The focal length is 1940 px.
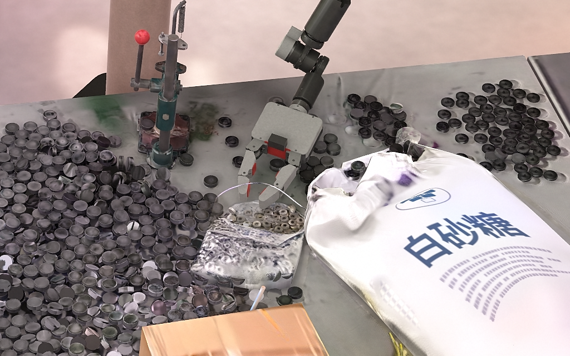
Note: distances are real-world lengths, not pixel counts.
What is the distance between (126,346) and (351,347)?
491 mm

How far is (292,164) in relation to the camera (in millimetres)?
4531

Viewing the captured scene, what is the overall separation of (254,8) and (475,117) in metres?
1.550

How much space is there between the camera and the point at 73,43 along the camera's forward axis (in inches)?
236.86

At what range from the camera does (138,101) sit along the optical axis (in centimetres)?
477.7

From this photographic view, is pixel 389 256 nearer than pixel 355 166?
Yes

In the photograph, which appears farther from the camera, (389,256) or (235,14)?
(235,14)

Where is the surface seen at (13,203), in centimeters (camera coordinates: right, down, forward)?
(-62.2, 5.8, 445.7)

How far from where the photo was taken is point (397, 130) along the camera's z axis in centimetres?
477.7

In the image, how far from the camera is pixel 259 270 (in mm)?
4336

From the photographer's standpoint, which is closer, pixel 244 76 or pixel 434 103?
pixel 434 103

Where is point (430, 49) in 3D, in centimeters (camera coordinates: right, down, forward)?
(46.2, -40.7, 617.0)

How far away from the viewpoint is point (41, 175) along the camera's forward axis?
4.511 metres

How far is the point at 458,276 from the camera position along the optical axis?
4196 millimetres

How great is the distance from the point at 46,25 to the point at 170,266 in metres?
1.921

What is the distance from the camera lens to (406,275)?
423.6 centimetres

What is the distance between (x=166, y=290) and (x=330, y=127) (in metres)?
0.715
